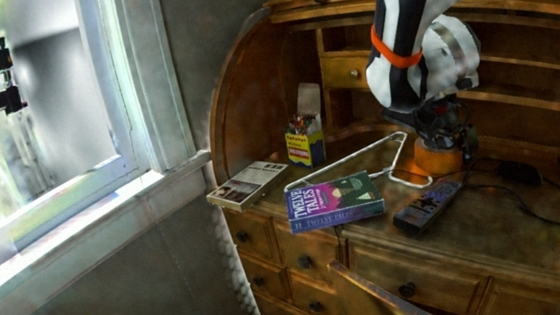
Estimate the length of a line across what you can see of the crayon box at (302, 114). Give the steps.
Real span ≈ 21.2 cm
Opposite edges: (300, 82), (307, 168)
Apparent span = sqrt((307 - 300)^2 + (168 - 82)^2) = 86 px
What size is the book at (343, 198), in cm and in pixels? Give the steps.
Real span ≈ 16.7 cm
Opposite edges: (287, 213), (378, 190)
Apparent span = sqrt((378 - 287)^2 + (213 - 190)^2) = 94 px
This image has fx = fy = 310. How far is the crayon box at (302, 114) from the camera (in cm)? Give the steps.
Distance from the camera = focal length * real span / apparent span = 310 * 21.2 / 86 = 76.4 cm
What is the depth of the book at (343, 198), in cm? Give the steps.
Distance from the camera = focal length * real span / apparent span = 310 * 16.7 / 94 = 55.1 cm
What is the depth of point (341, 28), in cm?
82.6
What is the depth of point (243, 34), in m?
0.690
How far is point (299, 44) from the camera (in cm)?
85.6
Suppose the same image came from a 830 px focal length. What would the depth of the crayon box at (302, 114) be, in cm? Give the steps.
Distance from the camera = focal length * real span / apparent span = 830 * 21.2 / 86 = 204.6 cm
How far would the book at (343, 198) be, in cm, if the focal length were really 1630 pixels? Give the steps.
Distance from the camera = focal length * real span / apparent span = 1630 * 16.7 / 94 = 289.6 cm
